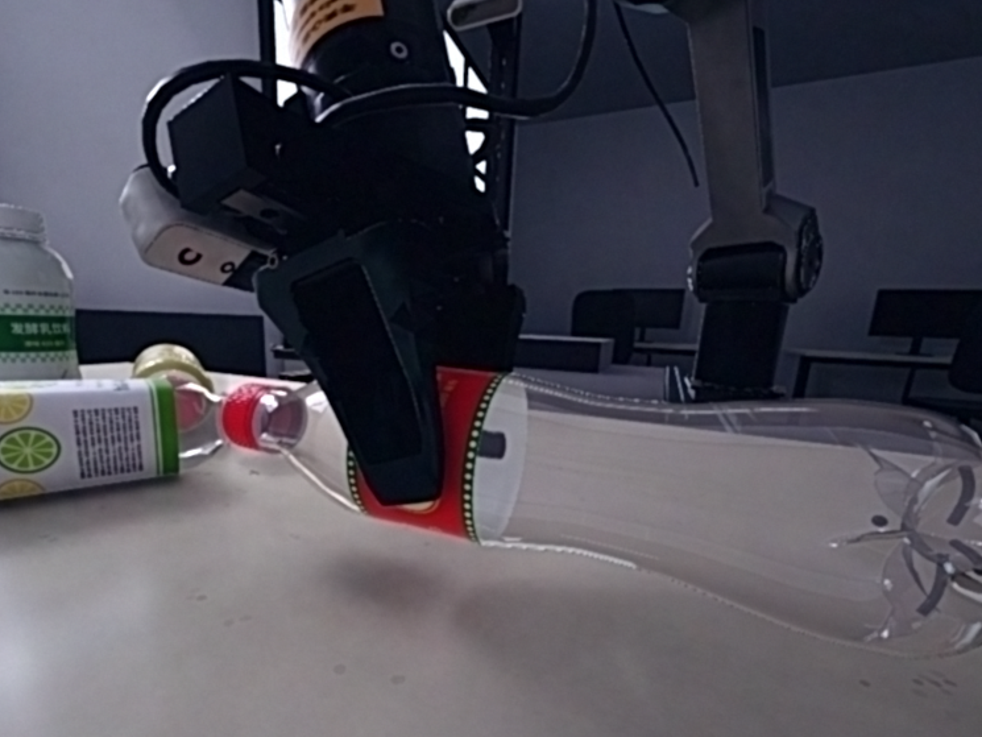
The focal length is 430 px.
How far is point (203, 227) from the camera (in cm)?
15.4
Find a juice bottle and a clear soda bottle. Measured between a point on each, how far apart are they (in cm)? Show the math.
Juice bottle: pixel (157, 431), depth ≈ 25.5 cm
Clear soda bottle: pixel (908, 526), depth ≈ 8.3 cm
Offset across the image ≈ 25.7 cm
Depth offset = 25.5 - 8.3 = 17.2 cm
Straight-line distance = √(offset across the image² + depth offset²) = √(25.7² + 17.2²) = 30.9 cm
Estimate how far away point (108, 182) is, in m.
1.239
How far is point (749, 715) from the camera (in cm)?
11.7
